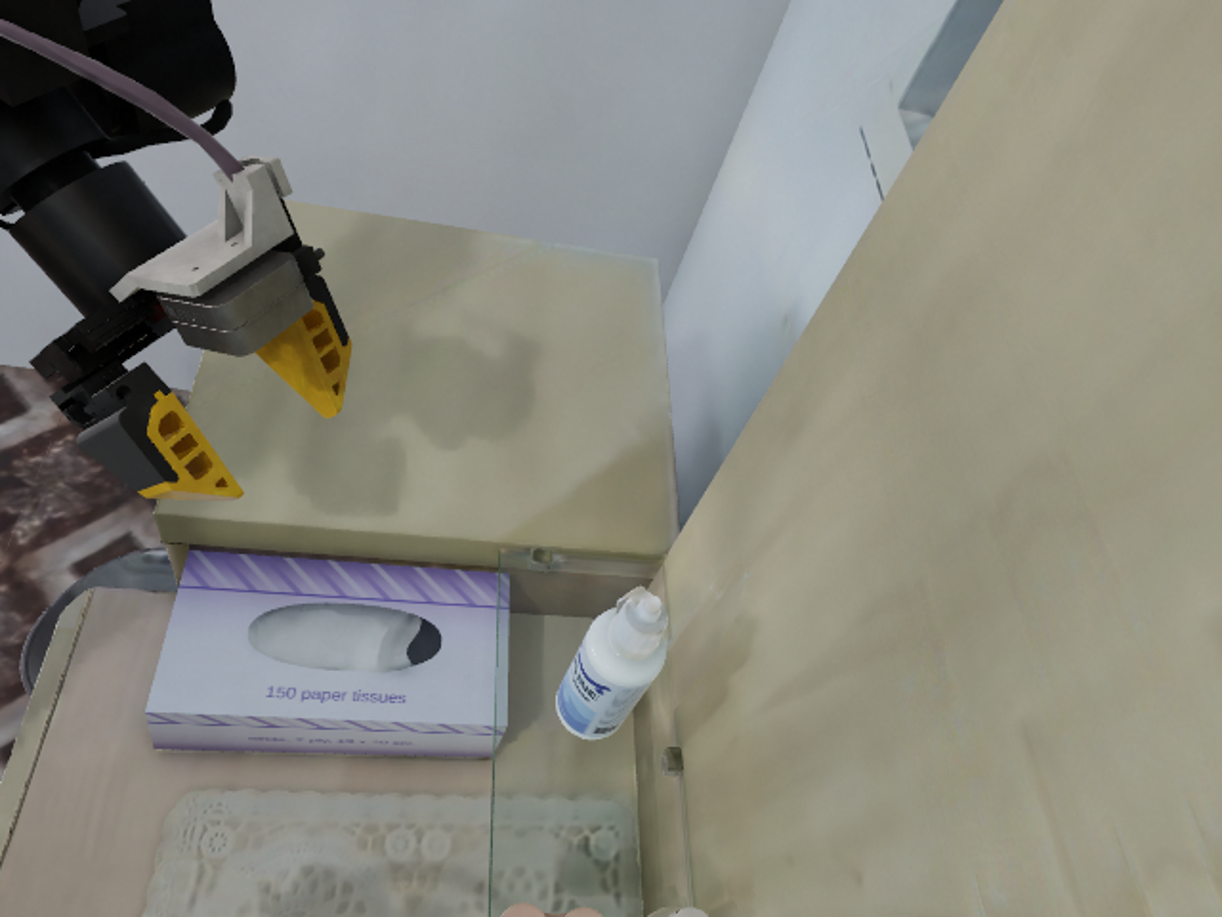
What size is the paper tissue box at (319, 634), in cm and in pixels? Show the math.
Actual span ≈ 10.1 cm
Edges: (248, 630), (412, 641)
Span in the image = √((412 - 248)² + (641 - 630)²) = 164 px
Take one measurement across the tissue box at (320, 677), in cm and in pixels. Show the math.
Actual span ≈ 12.4 cm
Edges: (318, 752), (324, 559)
Span in the image = √((324 - 318)² + (752 - 559)²) = 193 px
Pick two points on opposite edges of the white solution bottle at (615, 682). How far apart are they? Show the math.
Actual span ≈ 4.2 cm
Edges: (573, 659), (641, 697)
Span in the image = √((641 - 573)² + (697 - 659)²) = 78 px
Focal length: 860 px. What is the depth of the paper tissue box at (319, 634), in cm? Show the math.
Distance = focal length · actual span / span in the image = 860 · 10.1 / 164 = 53.0 cm
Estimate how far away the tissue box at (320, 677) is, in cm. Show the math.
Distance = focal length · actual span / span in the image = 860 · 12.4 / 193 = 55.3 cm
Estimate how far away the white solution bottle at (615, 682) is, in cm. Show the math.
Distance = focal length · actual span / span in the image = 860 · 4.2 / 78 = 46.3 cm
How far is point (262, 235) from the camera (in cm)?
33.6
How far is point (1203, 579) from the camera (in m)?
0.20
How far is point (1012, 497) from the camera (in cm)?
26.7
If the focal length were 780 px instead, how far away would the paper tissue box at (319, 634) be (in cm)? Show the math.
Distance = focal length · actual span / span in the image = 780 · 10.1 / 164 = 48.0 cm
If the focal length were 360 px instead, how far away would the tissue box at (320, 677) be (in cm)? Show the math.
Distance = focal length · actual span / span in the image = 360 · 12.4 / 193 = 23.1 cm
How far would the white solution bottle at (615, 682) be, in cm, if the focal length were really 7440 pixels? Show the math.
Distance = focal length · actual span / span in the image = 7440 · 4.2 / 78 = 400.6 cm
